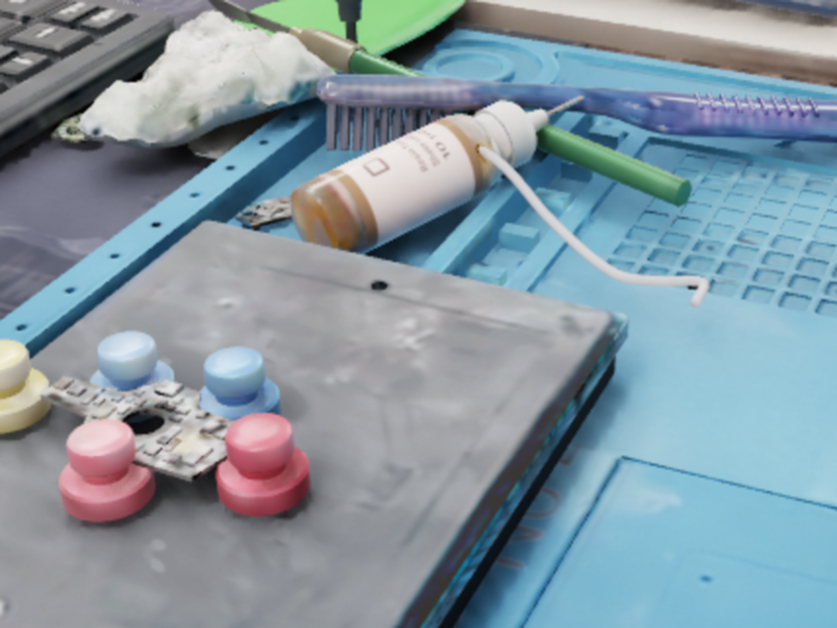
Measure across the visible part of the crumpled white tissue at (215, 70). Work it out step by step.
Physical span ≈ 5.4 cm
Endpoints: (80, 118), (298, 41)
Span in pixels = √((298 − 80)² + (118 − 41)²) = 231 px
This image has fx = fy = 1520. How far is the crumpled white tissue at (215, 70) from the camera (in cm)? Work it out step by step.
Distance from the camera = focal length × physical span ÷ span in pixels = 1520 × 5.4 ÷ 231 = 35.5 cm
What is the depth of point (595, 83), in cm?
41.5
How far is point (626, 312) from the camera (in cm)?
31.1
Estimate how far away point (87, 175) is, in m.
0.364
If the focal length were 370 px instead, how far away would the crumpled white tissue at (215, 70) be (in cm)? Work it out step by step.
Distance from the camera = focal length × physical span ÷ span in pixels = 370 × 5.4 ÷ 231 = 8.6 cm
